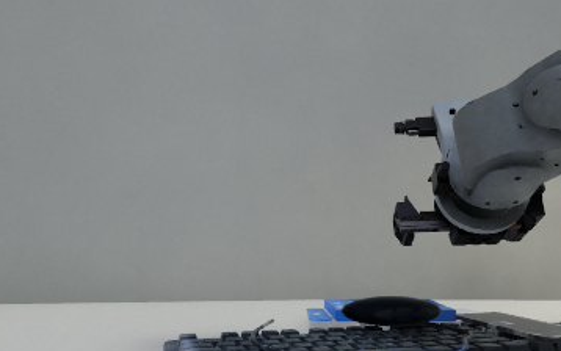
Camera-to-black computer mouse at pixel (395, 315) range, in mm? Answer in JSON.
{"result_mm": 492}
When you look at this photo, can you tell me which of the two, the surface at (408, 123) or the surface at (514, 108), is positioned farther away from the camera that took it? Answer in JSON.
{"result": "surface at (408, 123)"}
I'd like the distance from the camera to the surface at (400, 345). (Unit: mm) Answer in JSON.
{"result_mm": 431}
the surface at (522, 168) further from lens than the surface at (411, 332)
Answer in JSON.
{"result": false}
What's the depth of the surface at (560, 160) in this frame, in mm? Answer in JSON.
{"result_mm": 287}
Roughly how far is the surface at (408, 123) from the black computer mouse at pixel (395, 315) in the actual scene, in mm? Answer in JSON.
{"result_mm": 187}
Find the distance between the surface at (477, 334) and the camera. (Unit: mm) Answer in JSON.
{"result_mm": 475}
